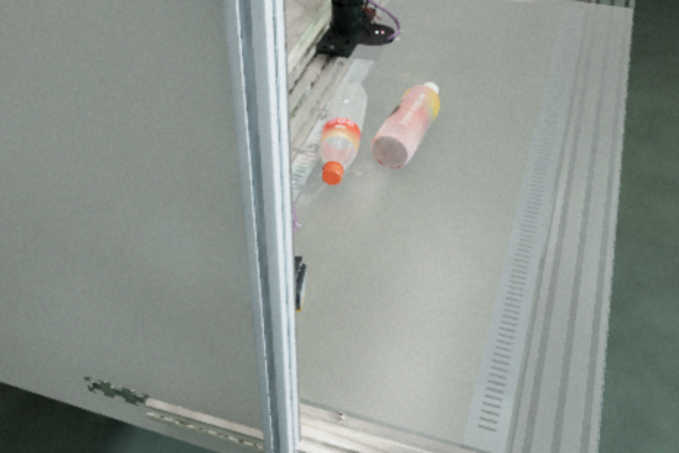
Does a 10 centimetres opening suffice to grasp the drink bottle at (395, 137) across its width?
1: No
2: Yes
2
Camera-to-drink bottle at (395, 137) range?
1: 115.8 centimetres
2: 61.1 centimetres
1
